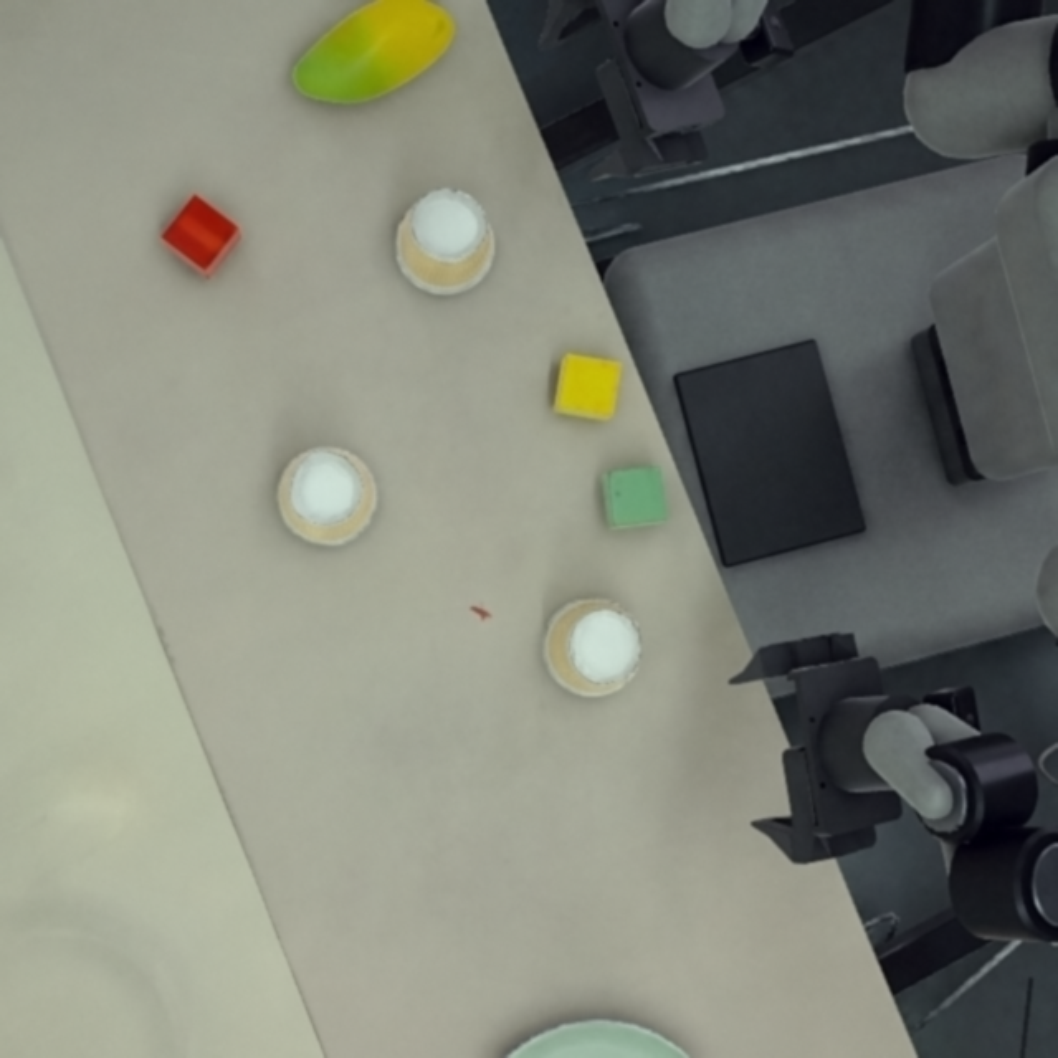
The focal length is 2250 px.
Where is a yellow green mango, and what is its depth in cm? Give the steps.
Pixel: (397, 33)
Edges: (307, 95), (439, 7)
Apparent span = √((439 − 307)² + (95 − 7)²) = 159 px
Physical span ≈ 11.2 cm
Distance from the camera = focal length × physical span / apparent span = 2250 × 11.2 / 159 = 158.5 cm
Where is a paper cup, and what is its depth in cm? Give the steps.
Pixel: (321, 513)
Edges: (292, 531), (362, 461)
Apparent span = √((362 − 292)² + (531 − 461)²) = 99 px
Physical span ≈ 7.0 cm
Distance from the camera = focal length × physical span / apparent span = 2250 × 7.0 / 99 = 159.1 cm
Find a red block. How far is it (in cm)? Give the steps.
Pixel: (215, 233)
Edges: (175, 216), (227, 256)
Apparent span = √((227 − 175)² + (256 − 216)²) = 66 px
Physical span ≈ 4.8 cm
Distance from the camera = focal length × physical span / apparent span = 2250 × 4.8 / 66 = 163.6 cm
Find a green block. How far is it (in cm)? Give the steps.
Pixel: (640, 490)
Edges: (605, 501), (664, 493)
Apparent span = √((664 − 605)² + (501 − 493)²) = 60 px
Physical span ≈ 4.2 cm
Distance from the camera = focal length × physical span / apparent span = 2250 × 4.2 / 60 = 157.5 cm
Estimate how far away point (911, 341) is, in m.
2.242
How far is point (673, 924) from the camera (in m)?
1.609
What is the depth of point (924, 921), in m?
2.337
